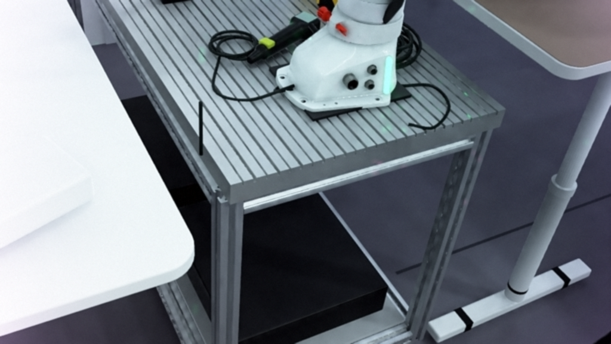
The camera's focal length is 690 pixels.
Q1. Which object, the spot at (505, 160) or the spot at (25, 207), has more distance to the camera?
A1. the spot at (505, 160)

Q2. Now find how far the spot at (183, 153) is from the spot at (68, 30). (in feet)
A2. 1.2 feet

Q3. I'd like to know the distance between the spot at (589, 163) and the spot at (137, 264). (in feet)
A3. 6.5 feet

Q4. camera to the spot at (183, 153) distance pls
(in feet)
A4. 3.9 feet

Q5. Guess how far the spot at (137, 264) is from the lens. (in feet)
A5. 3.0 feet

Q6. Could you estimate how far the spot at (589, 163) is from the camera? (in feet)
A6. 8.0 feet

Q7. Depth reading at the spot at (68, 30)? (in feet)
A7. 4.3 feet

